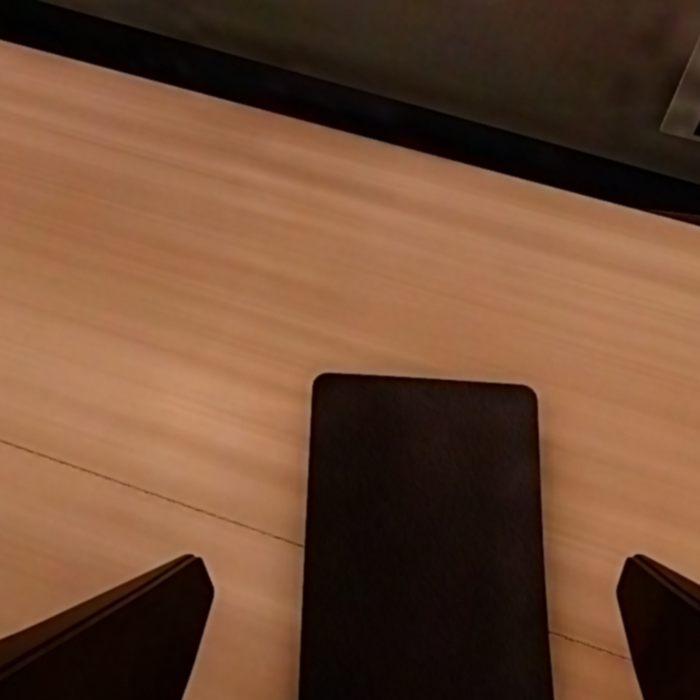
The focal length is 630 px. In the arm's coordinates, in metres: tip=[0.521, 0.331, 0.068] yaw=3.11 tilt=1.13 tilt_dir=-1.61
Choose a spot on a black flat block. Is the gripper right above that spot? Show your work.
Black flat block: pixel (389, 635)
Where the gripper would land: (416, 591)
Offset right in the image ≈ -0.006 m
Offset up in the image ≈ -0.009 m
Image right, in the arm's axes = (cos(yaw), sin(yaw)) = (cos(3.11), sin(3.11)) = (-1.000, 0.032)
Image up, in the arm's axes = (-sin(yaw), cos(yaw)) = (-0.032, -1.000)
Move = offset right × image right + offset up × image up = -0.006 × (-1.000, 0.032) + (-0.009) × (-0.032, -1.000) = (0.006, 0.009) m
Target = tip + move = (0.521, 0.331) + (0.006, 0.009) = (0.527, 0.340) m
Distance to move = √(0.006² + 0.009²) = 0.011 m
Lined up (within 0.02 m)? 0.011 < 0.02, so yes
